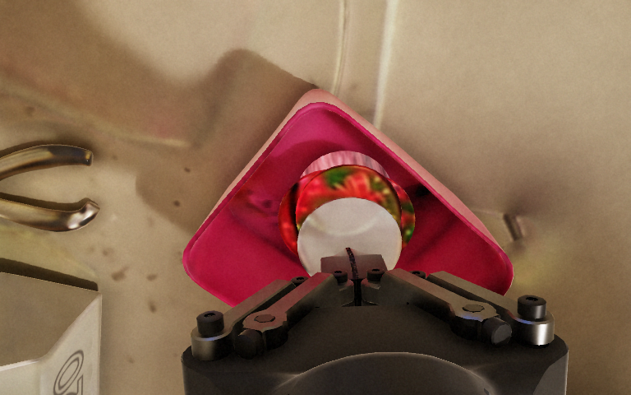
**Question:** Is it the case that the spot at pixel (378,258) is closer to the camera than the spot at pixel (16,287)? Yes or no?
**Answer:** yes

**Question:** In this picture, how far from the camera is the round disc seen at (292,237)? Reply in plain English.
**Answer:** Around 25.4cm.

**Question:** Is the spot at pixel (449,205) in excess of 30cm from the lens? Yes or no?
**Answer:** no

**Question:** What's the z-distance of the spot at pixel (59,251) from the camera? Reply in plain English.
**Answer:** Looks like 28.7cm.

**Question:** the camera and the spot at pixel (23,312) more than 10cm apart? Yes or no?
**Answer:** yes

**Question:** What depth does the camera see the spot at pixel (49,101) at? Reply in plain English.
**Answer:** Somewhere near 25.4cm.

